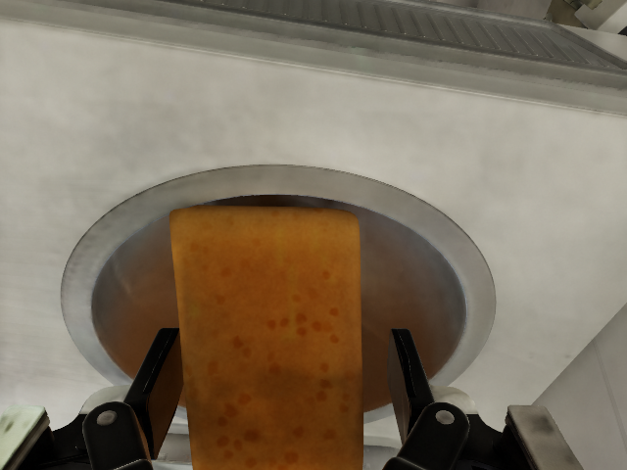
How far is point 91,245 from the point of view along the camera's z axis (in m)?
0.16

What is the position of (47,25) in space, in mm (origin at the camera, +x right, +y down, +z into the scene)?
(-62, -48, 115)

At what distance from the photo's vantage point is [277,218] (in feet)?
0.49

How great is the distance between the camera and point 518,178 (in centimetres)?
14.5

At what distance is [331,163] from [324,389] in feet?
0.21

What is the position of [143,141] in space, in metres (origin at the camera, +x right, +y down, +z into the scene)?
(-0.047, -0.026, 0.135)

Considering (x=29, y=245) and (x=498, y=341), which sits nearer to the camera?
(x=29, y=245)

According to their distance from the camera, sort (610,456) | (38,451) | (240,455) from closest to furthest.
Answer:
(38,451), (240,455), (610,456)

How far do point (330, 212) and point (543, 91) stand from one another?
68 mm

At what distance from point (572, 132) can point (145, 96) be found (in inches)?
4.50

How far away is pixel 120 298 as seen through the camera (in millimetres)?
206

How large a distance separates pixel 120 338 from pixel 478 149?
0.16 meters

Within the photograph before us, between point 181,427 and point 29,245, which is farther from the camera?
point 181,427

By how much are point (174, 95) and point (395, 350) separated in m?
0.10

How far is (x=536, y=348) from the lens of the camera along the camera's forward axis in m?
0.20

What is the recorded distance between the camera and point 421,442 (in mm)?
117

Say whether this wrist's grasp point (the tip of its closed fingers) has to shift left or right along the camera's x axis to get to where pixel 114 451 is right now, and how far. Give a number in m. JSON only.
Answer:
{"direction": "left", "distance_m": 0.037}

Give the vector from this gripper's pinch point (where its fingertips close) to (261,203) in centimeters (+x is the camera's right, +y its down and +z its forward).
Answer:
(-1.4, -5.0, 4.4)

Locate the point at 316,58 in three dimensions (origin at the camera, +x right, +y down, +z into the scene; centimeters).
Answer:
(0.1, -4.5, 12.5)

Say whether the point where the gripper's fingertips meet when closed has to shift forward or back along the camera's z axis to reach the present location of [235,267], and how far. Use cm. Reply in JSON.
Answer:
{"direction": "back", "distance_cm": 3.2}

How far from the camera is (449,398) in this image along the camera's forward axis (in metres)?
0.14

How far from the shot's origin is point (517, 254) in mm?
167

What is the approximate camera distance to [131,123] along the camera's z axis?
5.19 inches

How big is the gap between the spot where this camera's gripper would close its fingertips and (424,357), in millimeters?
78

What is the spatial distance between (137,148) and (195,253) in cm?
3.4

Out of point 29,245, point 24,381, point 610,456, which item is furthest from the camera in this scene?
point 24,381

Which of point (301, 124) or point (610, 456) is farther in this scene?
point (610, 456)
